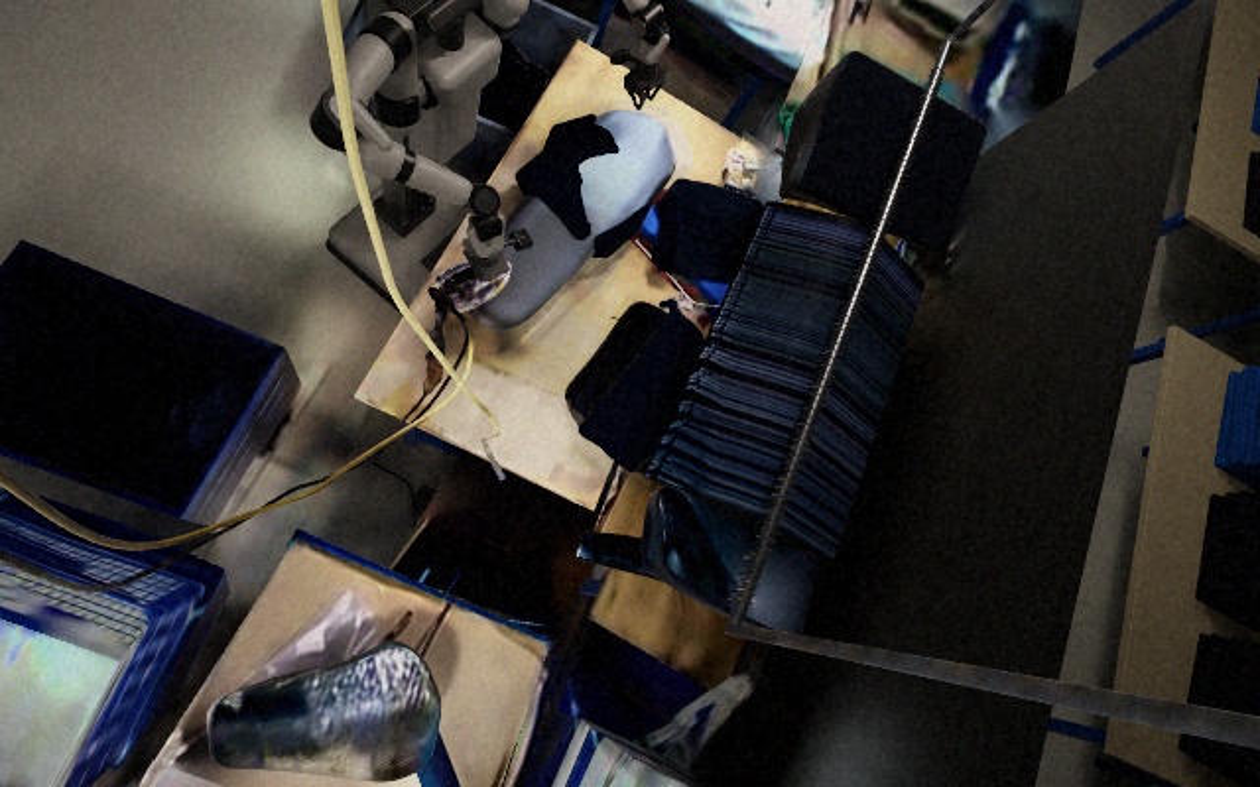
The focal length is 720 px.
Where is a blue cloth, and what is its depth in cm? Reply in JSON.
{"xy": [664, 229], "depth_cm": 203.4}
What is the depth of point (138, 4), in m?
2.54
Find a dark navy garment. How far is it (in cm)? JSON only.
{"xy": [575, 138], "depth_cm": 196.7}
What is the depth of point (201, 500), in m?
1.96
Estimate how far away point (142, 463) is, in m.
2.21
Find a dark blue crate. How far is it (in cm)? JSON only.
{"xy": [152, 427], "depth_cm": 223.8}
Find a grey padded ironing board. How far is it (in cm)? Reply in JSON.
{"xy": [640, 174], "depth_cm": 199.8}
